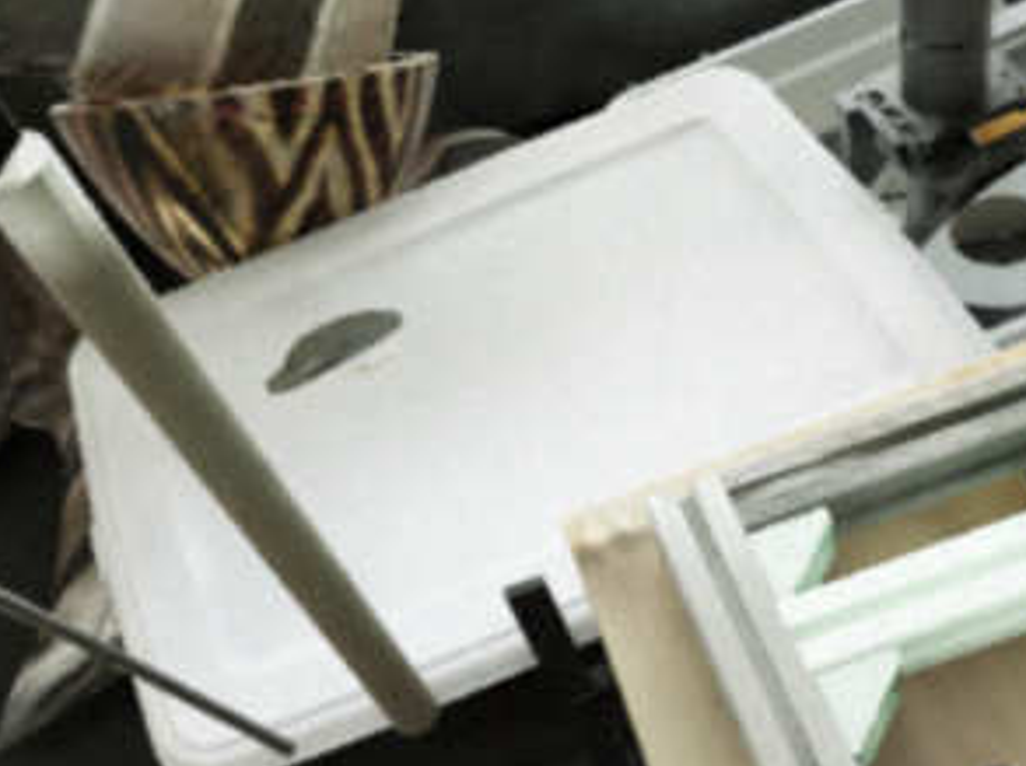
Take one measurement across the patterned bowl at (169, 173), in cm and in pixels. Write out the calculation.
Actual size ≈ 24.3 cm
Edge pixels: (105, 195), (416, 150)
Apparent size = √((416 − 105)² + (195 − 150)²) = 314 px
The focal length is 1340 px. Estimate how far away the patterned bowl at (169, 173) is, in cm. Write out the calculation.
Depth = focal length × actual size ÷ apparent size = 1340 × 24.3 ÷ 314 = 103.7 cm
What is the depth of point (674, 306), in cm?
93.1
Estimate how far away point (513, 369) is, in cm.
92.9
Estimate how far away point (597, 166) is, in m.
1.015
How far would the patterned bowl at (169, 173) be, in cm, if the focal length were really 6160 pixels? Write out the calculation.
Depth = focal length × actual size ÷ apparent size = 6160 × 24.3 ÷ 314 = 476.7 cm
